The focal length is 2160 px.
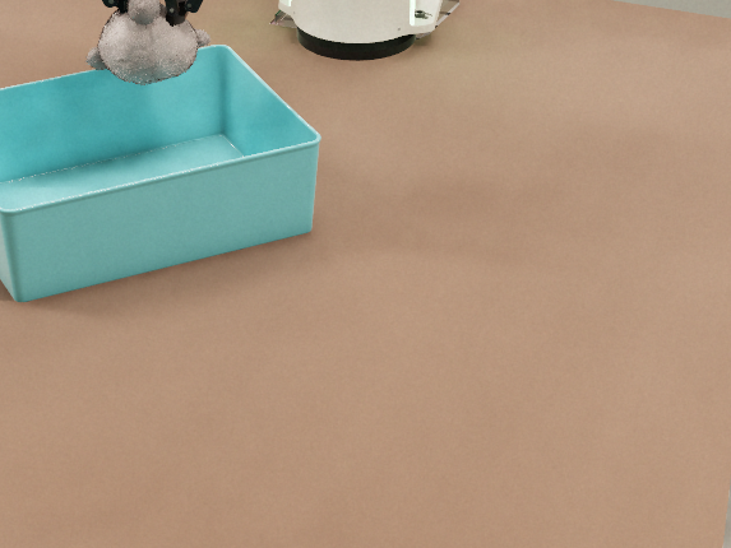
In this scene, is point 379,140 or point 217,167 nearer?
point 217,167

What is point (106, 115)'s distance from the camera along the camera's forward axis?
2201mm

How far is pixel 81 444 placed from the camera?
5.913 feet

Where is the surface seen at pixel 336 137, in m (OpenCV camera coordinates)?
(-0.031, -0.145, 2.274)

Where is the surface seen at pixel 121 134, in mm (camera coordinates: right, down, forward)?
(-251, -144, 2218)

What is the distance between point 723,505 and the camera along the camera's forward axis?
1733 mm

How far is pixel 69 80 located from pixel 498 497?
696 mm

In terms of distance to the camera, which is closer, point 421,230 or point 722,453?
point 722,453

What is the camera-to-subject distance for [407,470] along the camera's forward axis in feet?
5.81

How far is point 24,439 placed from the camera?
5.933ft

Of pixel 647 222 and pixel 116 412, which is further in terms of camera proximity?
pixel 647 222

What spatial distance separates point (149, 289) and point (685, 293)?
0.50m

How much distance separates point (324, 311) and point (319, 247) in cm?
11.5

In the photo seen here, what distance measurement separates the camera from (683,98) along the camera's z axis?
235.2 cm

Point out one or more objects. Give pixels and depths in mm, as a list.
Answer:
- grey plush toy (124, 51): 2066 mm

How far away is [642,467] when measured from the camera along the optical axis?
1777 mm

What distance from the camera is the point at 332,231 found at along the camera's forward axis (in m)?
2.10

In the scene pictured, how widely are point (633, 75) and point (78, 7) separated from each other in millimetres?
664
